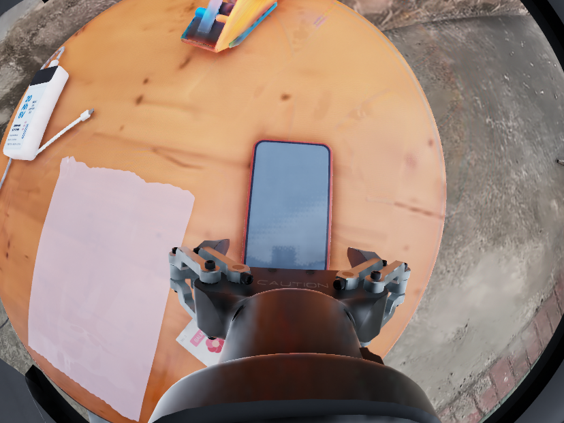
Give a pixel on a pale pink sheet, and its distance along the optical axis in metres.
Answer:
(125, 291), 0.232 metres

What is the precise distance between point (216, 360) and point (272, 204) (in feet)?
0.47

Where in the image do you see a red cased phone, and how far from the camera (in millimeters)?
(272, 238), 234 millimeters

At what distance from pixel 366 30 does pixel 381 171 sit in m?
0.21

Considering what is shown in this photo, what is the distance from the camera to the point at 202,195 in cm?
25.3

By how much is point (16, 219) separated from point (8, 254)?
53 mm

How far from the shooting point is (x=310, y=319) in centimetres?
7.2

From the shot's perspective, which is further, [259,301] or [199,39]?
[199,39]

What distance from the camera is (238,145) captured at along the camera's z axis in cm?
26.2

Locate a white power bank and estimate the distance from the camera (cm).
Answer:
(26,124), 24.0 cm

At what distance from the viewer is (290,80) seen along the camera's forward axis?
10.93 inches

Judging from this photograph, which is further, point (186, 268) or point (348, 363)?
point (186, 268)

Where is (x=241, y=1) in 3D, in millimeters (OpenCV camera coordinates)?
(-46, -238, 236)

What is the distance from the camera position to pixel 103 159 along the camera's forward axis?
0.26 m

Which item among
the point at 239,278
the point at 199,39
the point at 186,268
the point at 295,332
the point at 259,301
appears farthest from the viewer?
the point at 199,39

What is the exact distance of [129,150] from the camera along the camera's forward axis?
0.26m

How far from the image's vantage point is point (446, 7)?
91.1 centimetres

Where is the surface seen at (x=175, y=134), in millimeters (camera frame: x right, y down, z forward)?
(-115, -82, 265)

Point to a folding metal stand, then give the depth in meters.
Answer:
(562, 163), 0.811 meters

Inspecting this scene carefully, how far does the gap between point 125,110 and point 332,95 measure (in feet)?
0.81

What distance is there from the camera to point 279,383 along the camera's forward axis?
0.04 meters
